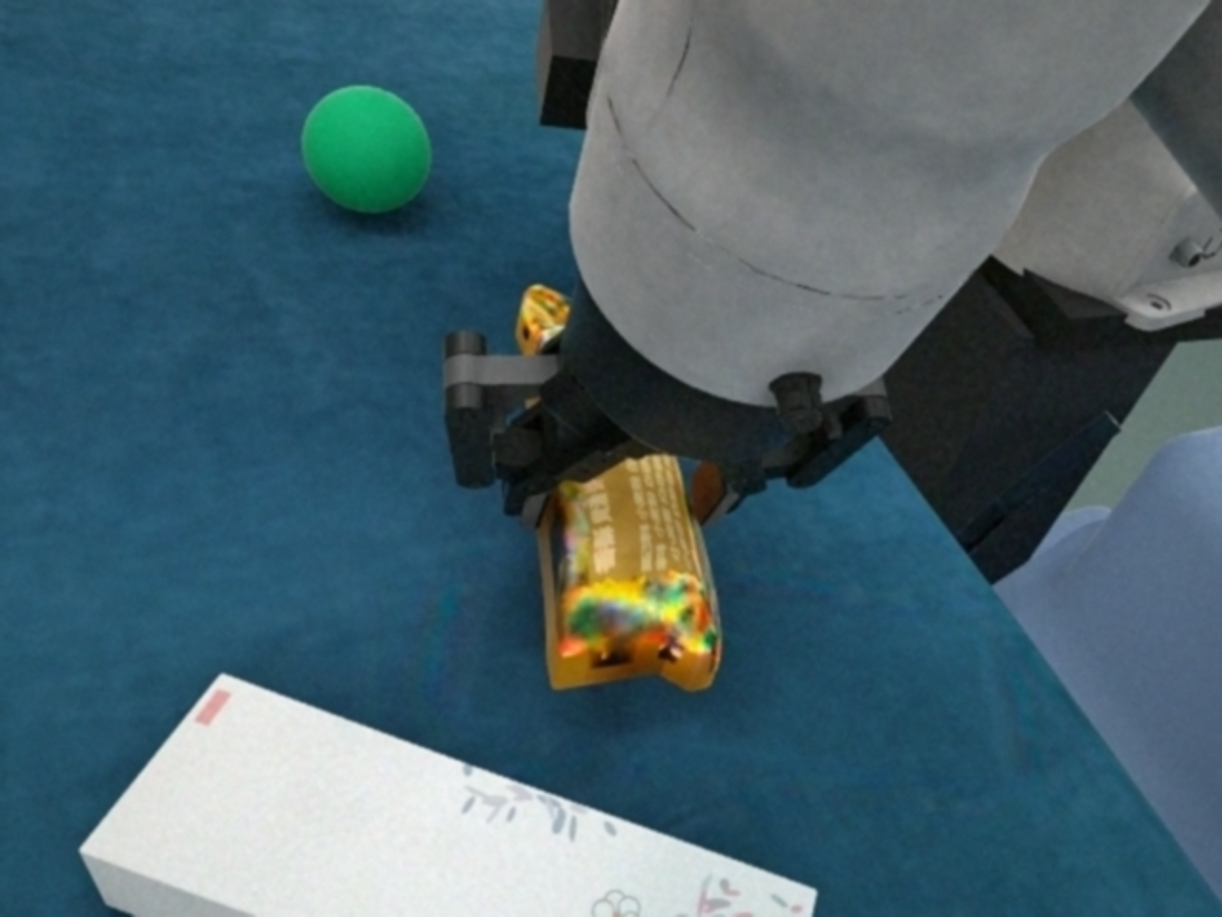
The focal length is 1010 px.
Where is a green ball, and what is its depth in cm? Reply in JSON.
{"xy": [365, 138], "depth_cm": 49.7}
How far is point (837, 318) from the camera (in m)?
0.19
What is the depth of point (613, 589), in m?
0.33
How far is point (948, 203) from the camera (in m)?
0.17
